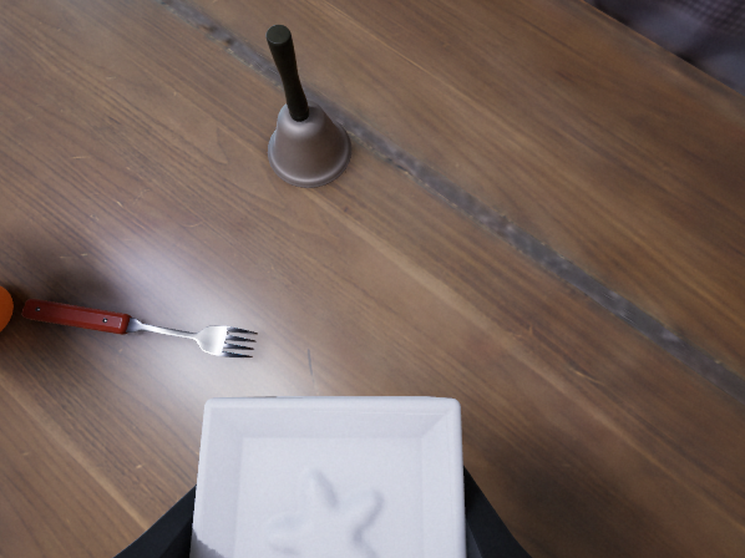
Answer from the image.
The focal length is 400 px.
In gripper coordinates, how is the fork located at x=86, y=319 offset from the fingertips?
Left 22.8cm / down 7.7cm / forward 20.5cm.
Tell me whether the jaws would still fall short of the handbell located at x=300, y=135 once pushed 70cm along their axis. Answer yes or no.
No.
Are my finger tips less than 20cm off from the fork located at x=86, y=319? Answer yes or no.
No.
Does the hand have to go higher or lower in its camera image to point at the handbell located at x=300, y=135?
Up.
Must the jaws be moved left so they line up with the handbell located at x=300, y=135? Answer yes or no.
Yes.
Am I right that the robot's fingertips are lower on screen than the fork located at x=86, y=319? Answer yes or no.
Yes.
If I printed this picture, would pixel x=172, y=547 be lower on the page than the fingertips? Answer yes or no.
Yes.
